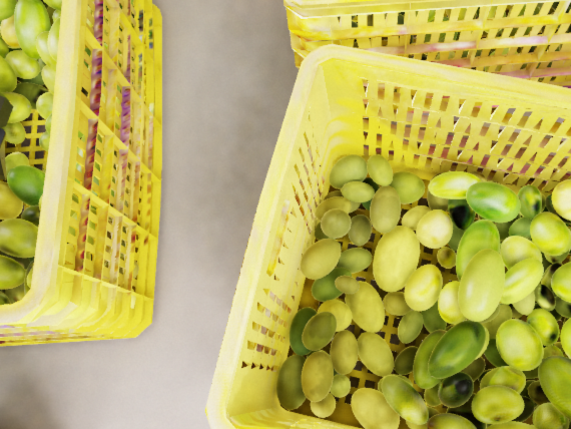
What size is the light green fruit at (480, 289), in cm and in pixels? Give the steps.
True size: about 7.9 cm
Endpoints: (473, 320), (491, 248)
Size in pixels = sqrt((491 - 473)^2 + (320 - 248)^2) = 74 px
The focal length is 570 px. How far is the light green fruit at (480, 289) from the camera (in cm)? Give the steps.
Distance = focal length * true size / size in pixels = 570 * 7.9 / 74 = 60.9 cm
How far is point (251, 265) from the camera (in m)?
0.47
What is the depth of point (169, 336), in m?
0.71
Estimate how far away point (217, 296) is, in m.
0.73
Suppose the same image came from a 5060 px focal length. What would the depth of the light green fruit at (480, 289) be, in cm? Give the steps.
Distance = focal length * true size / size in pixels = 5060 * 7.9 / 74 = 540.2 cm
